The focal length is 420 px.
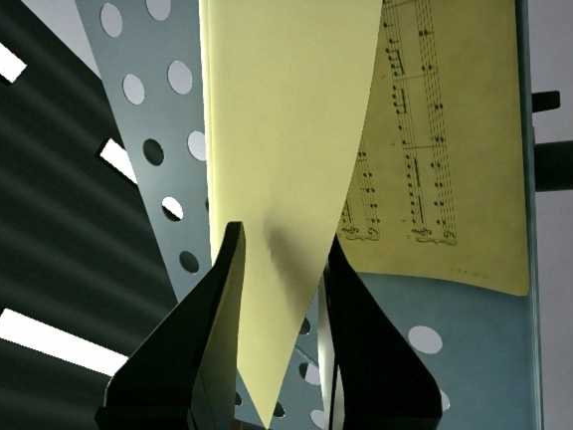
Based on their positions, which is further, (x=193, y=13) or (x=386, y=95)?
(x=193, y=13)

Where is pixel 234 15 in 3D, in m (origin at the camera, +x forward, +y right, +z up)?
(0.142, -0.017, 0.067)

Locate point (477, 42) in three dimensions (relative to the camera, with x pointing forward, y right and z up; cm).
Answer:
(16.5, 7.5, 6.8)

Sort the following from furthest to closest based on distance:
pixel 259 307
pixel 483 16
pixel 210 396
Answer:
pixel 259 307, pixel 483 16, pixel 210 396

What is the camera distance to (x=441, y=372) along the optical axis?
0.25 m

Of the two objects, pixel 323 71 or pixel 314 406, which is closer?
pixel 323 71

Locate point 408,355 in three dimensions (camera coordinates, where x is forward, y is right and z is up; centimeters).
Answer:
(10.7, 3.1, -3.6)

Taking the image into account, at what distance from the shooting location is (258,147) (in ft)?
0.51

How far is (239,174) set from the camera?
175 millimetres

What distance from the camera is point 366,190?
0.23m

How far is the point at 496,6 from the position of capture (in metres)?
0.15

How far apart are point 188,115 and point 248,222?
0.12 m

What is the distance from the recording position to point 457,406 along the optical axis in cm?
25.3

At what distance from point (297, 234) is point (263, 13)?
0.224 feet

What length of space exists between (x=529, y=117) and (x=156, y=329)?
138 mm

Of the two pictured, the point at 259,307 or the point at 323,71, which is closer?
the point at 323,71

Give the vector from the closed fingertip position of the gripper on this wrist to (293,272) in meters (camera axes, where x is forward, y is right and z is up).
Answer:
(-0.020, 0.005, -0.007)

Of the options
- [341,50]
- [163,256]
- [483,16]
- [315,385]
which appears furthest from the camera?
[163,256]

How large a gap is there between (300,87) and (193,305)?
0.07 m

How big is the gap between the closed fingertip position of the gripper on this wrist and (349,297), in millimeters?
51

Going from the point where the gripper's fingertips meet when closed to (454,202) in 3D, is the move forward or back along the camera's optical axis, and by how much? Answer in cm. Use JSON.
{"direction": "forward", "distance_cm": 2.8}

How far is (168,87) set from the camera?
272mm

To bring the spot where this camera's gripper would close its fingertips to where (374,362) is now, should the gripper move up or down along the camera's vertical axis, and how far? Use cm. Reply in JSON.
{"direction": "down", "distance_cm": 2.4}

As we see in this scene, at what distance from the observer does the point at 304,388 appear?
0.32 meters

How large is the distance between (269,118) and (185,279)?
0.739 ft

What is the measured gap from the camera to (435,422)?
0.10 metres

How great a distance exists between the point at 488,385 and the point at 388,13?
20.4cm
